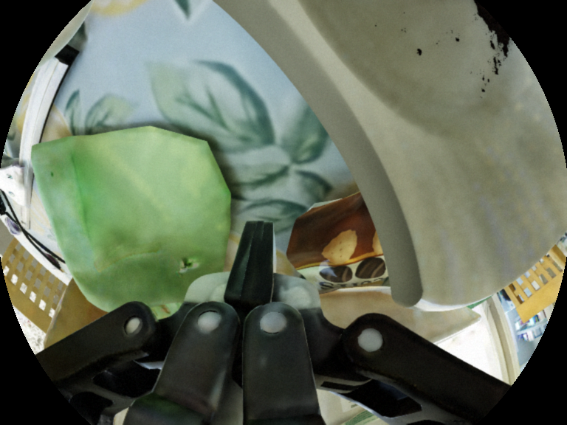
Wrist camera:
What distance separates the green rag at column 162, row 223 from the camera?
8.6 centimetres
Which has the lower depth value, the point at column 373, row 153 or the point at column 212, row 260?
The point at column 373, row 153
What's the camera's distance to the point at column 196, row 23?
3.9 centimetres
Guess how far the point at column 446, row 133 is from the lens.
5.1 centimetres
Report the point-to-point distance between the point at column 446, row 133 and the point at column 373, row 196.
6.5 centimetres
